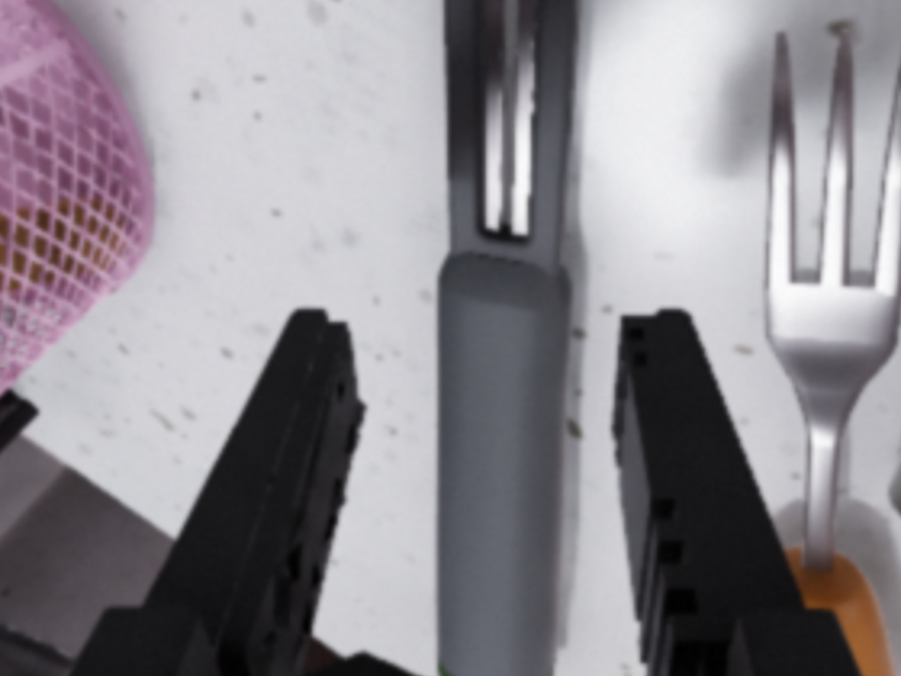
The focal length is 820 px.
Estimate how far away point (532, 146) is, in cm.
10.4
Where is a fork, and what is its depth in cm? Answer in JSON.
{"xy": [809, 326], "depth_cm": 11.2}
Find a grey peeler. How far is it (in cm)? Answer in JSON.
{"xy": [490, 510], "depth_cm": 13.6}
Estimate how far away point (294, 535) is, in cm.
6.5
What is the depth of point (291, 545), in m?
0.064
